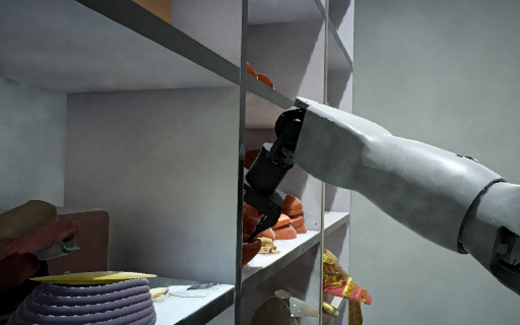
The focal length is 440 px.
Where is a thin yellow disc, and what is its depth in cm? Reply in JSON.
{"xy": [91, 277], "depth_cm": 46.8}
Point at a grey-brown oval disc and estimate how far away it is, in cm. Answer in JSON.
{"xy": [283, 315], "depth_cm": 118.5}
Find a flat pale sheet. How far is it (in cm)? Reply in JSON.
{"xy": [198, 289], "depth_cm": 61.1}
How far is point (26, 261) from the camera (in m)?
0.475
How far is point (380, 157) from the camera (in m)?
0.538
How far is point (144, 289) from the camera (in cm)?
47.7
